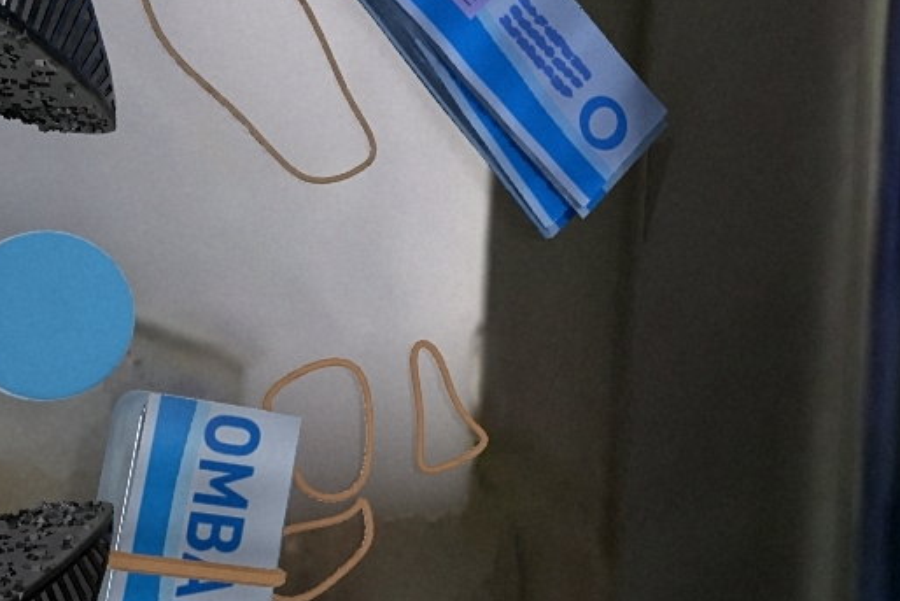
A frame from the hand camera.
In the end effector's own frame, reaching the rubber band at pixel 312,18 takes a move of 0.4 in right, 2.6 in up and 3.5 in forward.
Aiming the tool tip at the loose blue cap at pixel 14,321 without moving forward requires 1.4 in left and 0.0 in down.
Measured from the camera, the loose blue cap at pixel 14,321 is 9.8 in away.
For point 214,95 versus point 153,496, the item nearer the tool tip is point 153,496.
